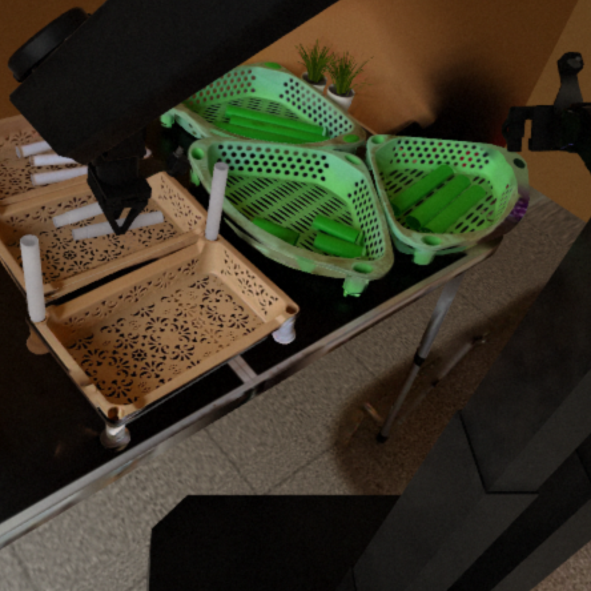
> Can you see whether the beige tray at (123, 344) or point (208, 550) is farther from the camera?
Point (208, 550)
> Guess how far point (246, 269) is from the lens. A rough figure will do.
36 inches
> How far do you reckon the beige tray at (123, 344) is from the potted plant at (337, 91)? A rough figure will do.
28 inches
> Could you estimate how far the potted plant at (337, 91) is from the camera? A rough figure will do.
51 inches
